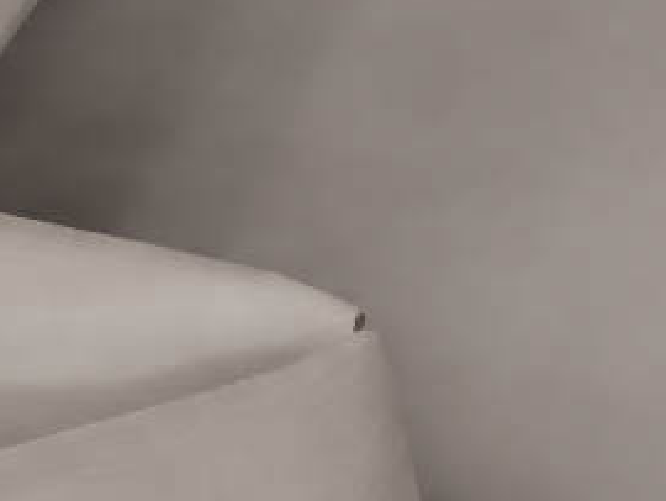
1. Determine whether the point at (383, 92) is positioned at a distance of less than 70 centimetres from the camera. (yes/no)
Yes.
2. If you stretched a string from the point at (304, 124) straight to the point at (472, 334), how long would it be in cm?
About 3.4 centimetres.
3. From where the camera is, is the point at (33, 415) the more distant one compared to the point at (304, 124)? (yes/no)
No.
